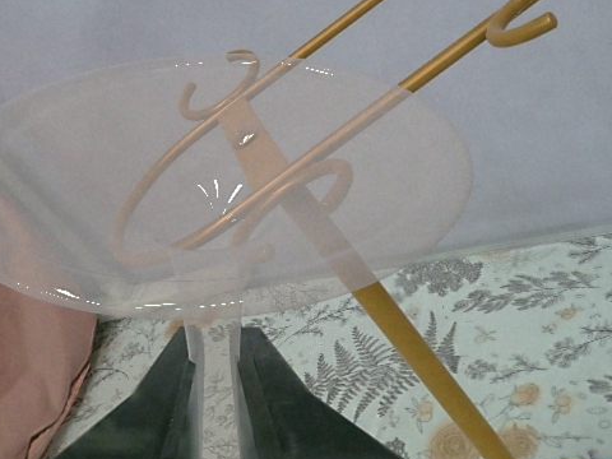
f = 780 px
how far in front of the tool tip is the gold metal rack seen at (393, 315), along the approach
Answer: Moving straight along its axis, the tool tip reaches the level of the gold metal rack seen at (393, 315) after 6.9 centimeters.
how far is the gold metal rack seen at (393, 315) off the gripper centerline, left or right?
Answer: The side offset from the fingertips to the gold metal rack seen at (393, 315) works out to 6.2 centimeters right.
